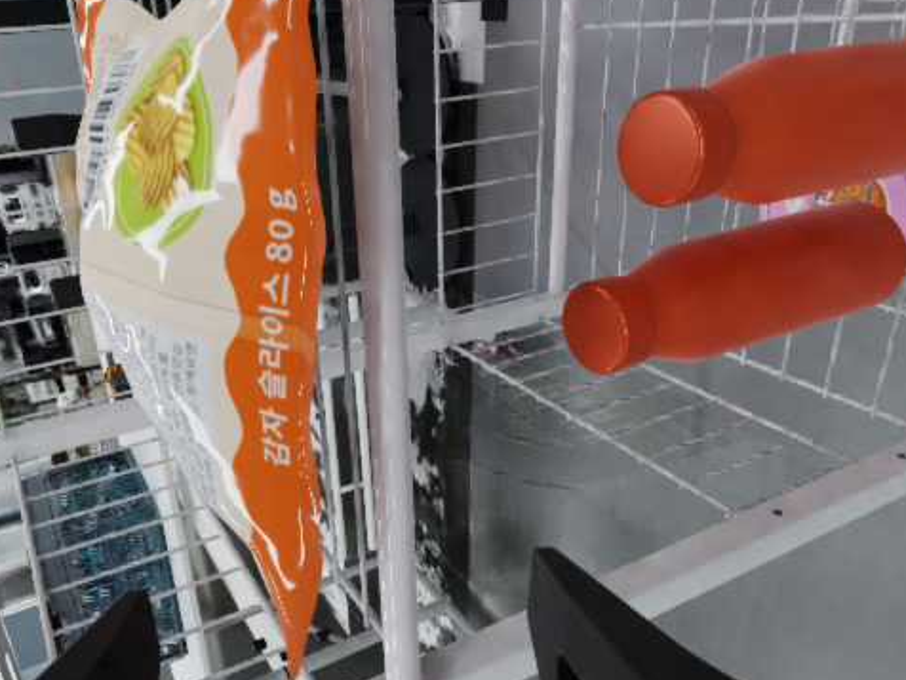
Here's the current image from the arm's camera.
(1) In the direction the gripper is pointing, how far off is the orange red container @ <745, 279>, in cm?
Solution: About 18.0 cm along the axis.
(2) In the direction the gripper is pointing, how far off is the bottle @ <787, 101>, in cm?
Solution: About 15.7 cm along the axis.
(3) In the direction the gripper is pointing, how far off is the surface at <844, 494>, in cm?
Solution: About 15.6 cm along the axis.
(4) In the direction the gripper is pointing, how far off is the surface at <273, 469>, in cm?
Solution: About 6.7 cm along the axis.
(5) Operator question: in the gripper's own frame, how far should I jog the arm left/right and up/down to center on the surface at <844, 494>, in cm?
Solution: To line the gripper up with the surface at <844, 494> in its own frame, it should move 20.7 cm to the right and 10.9 cm down.
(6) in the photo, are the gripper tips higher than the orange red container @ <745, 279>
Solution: No.
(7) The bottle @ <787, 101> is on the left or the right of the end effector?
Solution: Right for the bottle @ <787, 101>.
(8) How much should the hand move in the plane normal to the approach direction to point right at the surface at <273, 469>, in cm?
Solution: To line the gripper up with the surface at <273, 469> in its own frame, it should move 1.5 cm to the left and 2.4 cm down.
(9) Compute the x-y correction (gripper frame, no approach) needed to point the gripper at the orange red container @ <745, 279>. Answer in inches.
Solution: You'd move 6.2 in to the right and 1.0 in down.
